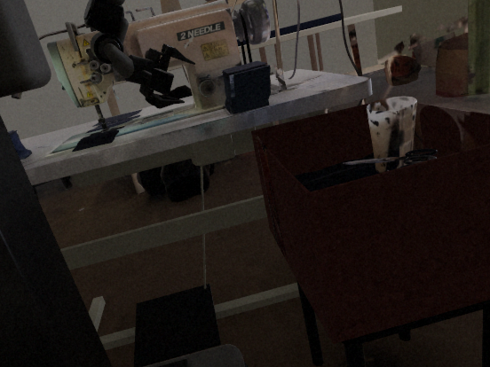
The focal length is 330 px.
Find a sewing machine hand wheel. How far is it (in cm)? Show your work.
Location: (254, 17)
Opposite edges: (247, 0), (256, 44)
Span in the image = √((256 − 247)² + (44 − 0)²) = 45 px
Real span ≈ 10.7 cm
Depth = focal length × real span / span in the image = 330 × 10.7 / 45 = 78.5 cm
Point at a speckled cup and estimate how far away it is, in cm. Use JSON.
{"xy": [399, 132], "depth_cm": 64.4}
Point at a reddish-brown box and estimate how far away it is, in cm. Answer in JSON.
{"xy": [398, 261], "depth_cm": 49.3}
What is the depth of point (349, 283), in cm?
49.6
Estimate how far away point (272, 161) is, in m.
0.612
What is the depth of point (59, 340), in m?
0.394
